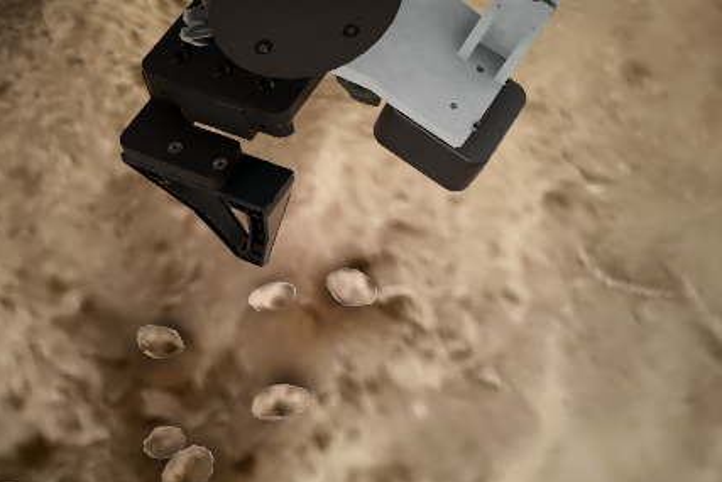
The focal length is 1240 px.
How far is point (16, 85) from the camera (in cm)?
64.3
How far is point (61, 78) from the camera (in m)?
0.647
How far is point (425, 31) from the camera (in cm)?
44.2
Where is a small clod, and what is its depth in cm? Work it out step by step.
Pixel: (352, 295)
Endpoints: (328, 287), (375, 287)
Span in pixels = 375 - 328 = 47 px
Actual span ≈ 2.3 cm
Depth = focal length × actual span / span in pixels = 1240 × 2.3 / 47 = 60.7 cm
